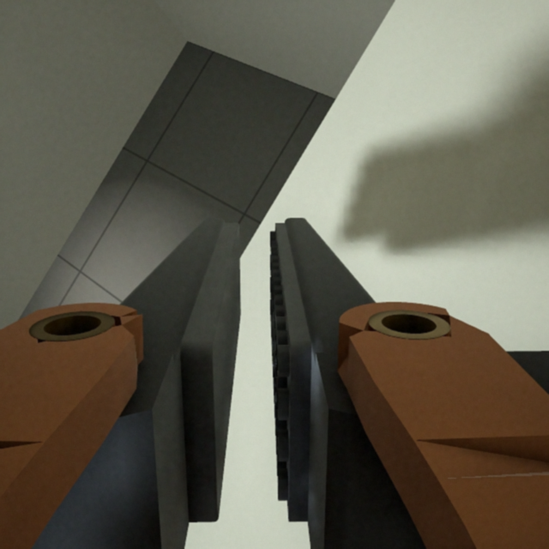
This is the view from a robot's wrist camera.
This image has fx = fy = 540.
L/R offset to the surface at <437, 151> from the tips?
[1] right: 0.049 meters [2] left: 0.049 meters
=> [1] right: 0.049 meters
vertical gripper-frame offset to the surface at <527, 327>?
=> Down: 0.017 meters
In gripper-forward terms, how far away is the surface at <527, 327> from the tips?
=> 0.011 meters
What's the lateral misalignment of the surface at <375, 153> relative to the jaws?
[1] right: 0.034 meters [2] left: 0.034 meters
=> [1] right: 0.034 meters
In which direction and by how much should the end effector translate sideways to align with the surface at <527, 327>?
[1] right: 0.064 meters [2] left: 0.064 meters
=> [1] right: 0.064 meters
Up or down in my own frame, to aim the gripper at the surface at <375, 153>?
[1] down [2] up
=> [2] up
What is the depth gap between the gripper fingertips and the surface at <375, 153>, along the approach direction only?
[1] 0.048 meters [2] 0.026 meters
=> [1] 0.048 meters
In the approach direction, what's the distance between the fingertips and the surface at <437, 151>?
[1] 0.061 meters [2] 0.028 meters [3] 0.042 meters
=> [3] 0.042 meters
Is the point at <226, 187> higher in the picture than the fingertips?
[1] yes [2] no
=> [1] yes
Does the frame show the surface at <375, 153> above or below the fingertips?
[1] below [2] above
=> [2] above
